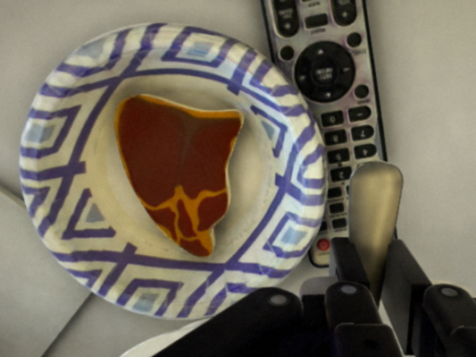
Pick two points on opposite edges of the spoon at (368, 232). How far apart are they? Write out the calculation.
True size ≈ 1.6 cm
Edges: (348, 229), (393, 237)
Size in pixels = √((393 − 348)² + (237 − 229)²) = 46 px
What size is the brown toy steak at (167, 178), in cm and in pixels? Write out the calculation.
True size ≈ 6.9 cm
Edges: (159, 230), (181, 103)
Size in pixels = √((181 − 159)² + (230 − 103)²) = 129 px
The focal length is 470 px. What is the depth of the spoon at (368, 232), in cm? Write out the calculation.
Depth = focal length × true size ÷ size in pixels = 470 × 1.6 ÷ 46 = 16.3 cm
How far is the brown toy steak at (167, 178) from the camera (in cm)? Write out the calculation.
Depth = focal length × true size ÷ size in pixels = 470 × 6.9 ÷ 129 = 25.1 cm
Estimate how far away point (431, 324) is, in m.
0.121
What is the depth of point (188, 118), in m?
0.243
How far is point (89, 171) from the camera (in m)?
0.261
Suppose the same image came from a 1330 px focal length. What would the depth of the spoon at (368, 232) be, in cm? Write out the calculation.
Depth = focal length × true size ÷ size in pixels = 1330 × 1.6 ÷ 46 = 46.3 cm
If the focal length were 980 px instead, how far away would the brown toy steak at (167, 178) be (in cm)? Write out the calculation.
Depth = focal length × true size ÷ size in pixels = 980 × 6.9 ÷ 129 = 52.4 cm
